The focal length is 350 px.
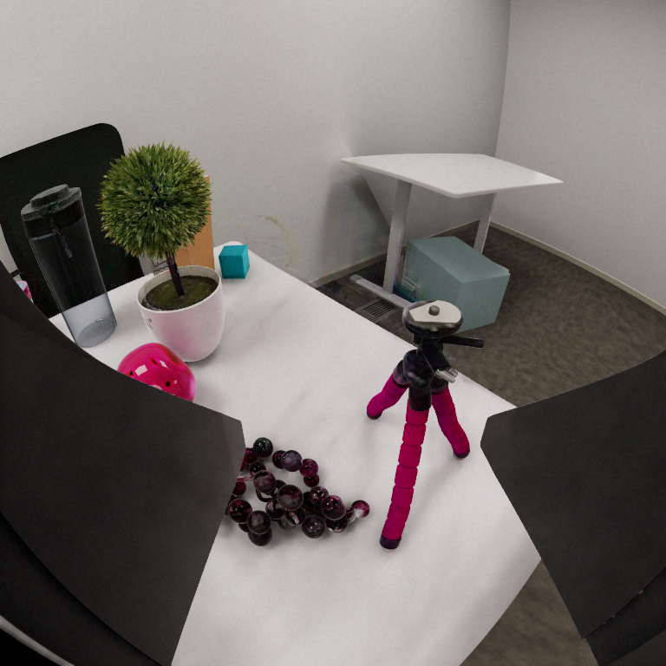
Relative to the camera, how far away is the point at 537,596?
0.658 metres

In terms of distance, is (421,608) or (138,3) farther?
(138,3)

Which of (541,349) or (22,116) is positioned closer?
(22,116)

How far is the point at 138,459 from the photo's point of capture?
4.3 cm

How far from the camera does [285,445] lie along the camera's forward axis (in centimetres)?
29.7

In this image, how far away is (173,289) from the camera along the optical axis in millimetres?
363

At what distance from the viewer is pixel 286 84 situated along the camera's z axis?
1.156 m

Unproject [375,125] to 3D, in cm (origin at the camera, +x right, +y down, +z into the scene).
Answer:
(22.0, -108.6, 157.2)

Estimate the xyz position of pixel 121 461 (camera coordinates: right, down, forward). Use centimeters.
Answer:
(-2.9, 1.8, 3.9)

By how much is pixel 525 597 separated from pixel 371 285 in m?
1.591

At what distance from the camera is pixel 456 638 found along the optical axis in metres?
0.168

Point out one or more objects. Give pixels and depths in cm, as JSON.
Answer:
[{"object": "flexible tripod", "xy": [432, 316], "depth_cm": 18.0}, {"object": "dark purple grapes", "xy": [281, 503], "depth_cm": 21.4}, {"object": "blue cube", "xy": [239, 266], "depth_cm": 51.7}, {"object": "green potted plant", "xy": [141, 187], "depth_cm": 23.5}, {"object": "clear grey water bottle", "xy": [80, 296], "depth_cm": 34.5}]

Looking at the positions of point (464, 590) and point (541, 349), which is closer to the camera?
point (464, 590)

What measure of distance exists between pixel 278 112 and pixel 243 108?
0.167m

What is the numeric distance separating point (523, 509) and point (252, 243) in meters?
1.530

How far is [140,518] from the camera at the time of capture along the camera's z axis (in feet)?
0.137

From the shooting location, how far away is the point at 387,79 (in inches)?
57.02

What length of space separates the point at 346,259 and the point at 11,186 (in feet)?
5.482
